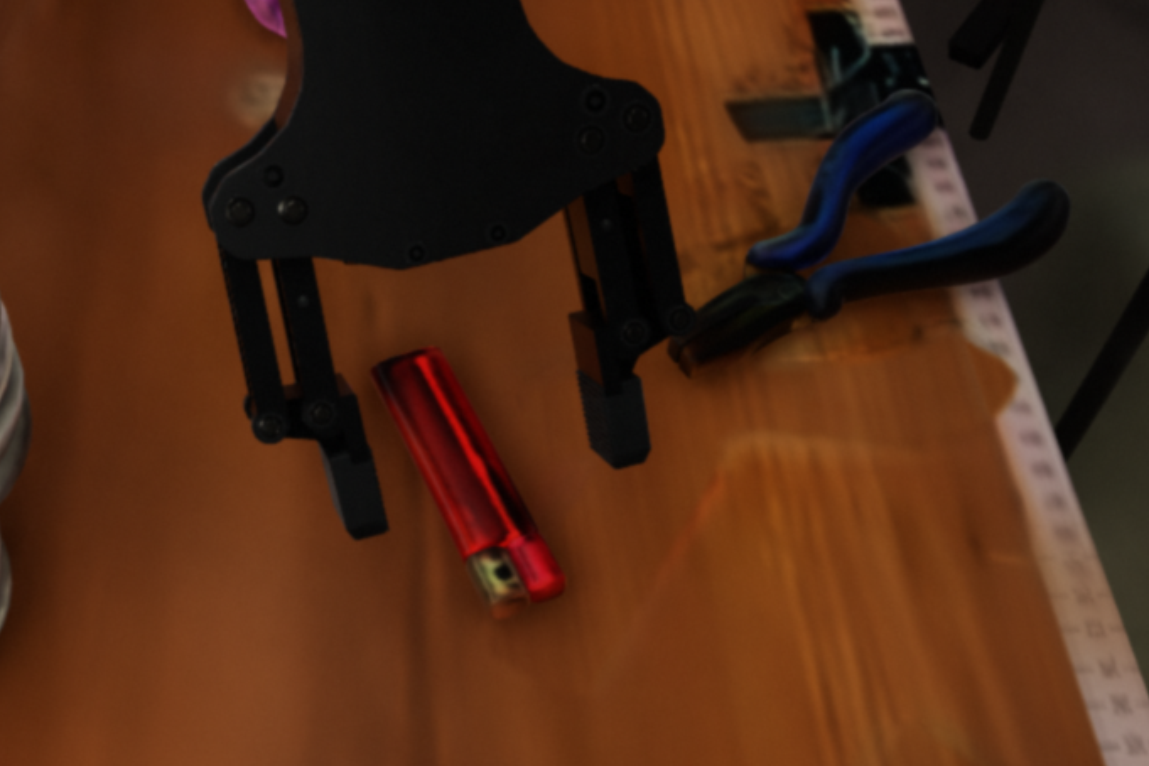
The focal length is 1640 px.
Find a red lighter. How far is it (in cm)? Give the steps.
Pixel: (505, 555)
Opposite edges: (432, 497), (502, 462)
Span in the image = √((502 − 432)² + (497 − 462)²) = 78 px
True span ≈ 2.1 cm
Distance from the camera = focal length × true span / span in the image = 1640 × 2.1 / 78 = 44.2 cm
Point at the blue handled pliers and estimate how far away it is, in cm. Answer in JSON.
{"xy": [722, 323], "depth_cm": 45.2}
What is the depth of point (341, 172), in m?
0.312
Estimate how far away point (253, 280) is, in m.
0.316
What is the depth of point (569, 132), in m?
0.317
